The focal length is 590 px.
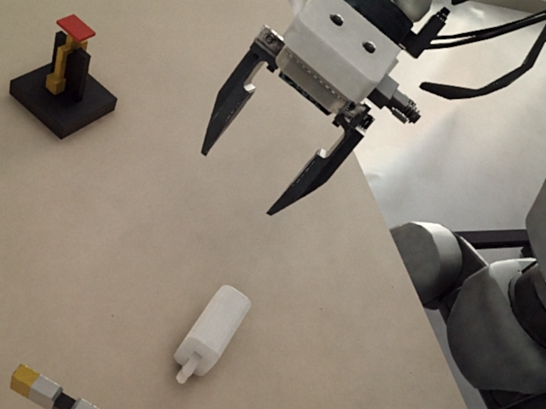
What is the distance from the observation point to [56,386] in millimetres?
228

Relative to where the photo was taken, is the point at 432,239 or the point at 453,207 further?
the point at 453,207

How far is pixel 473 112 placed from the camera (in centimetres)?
219.9

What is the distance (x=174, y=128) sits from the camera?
1.631 ft

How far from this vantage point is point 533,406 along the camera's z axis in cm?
59.1

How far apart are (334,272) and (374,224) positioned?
7.2 centimetres

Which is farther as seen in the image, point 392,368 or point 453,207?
point 453,207

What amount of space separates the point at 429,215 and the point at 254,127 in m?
1.33

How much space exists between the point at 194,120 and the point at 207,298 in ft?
0.56

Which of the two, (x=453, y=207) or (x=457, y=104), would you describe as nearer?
(x=453, y=207)

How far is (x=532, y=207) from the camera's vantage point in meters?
0.55

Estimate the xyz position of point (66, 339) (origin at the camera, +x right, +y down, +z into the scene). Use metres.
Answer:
(-0.126, 0.083, 0.362)

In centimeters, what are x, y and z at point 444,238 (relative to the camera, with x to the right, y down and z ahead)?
(19.4, 3.8, 67.3)

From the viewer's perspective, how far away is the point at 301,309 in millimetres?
441

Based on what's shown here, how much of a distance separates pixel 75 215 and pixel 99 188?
3.0cm

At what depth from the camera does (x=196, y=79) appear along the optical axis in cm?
54.2

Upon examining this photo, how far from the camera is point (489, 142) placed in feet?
6.96
